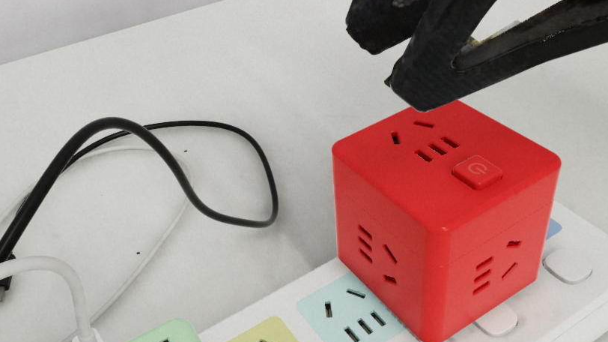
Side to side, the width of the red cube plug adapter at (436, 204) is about nine centimetres.
